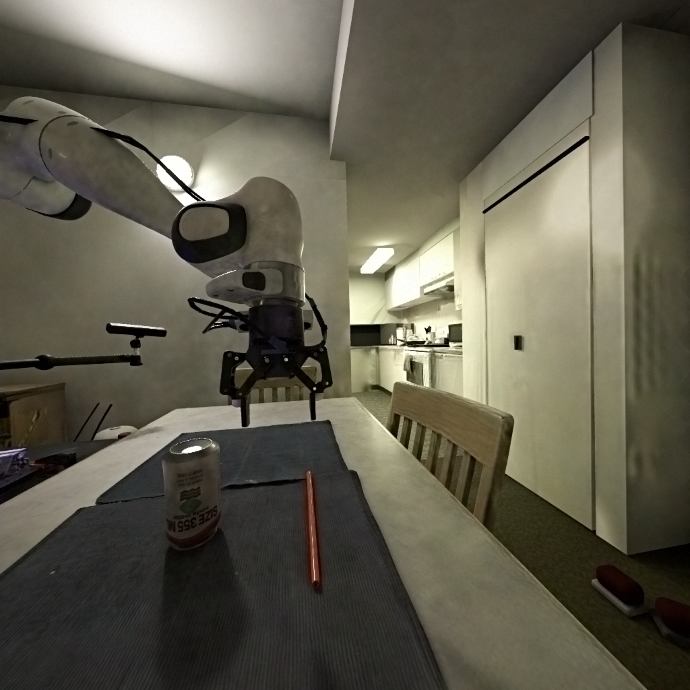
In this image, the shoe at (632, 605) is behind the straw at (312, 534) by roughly 58.2 centimeters.
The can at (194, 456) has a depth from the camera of 31.9 centimeters.
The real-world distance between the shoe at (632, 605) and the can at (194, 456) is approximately 157.3 centimeters.
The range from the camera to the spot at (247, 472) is 50.7 centimeters.
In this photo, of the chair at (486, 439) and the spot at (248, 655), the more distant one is the chair at (486, 439).
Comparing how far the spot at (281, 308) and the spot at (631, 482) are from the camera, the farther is the spot at (631, 482).
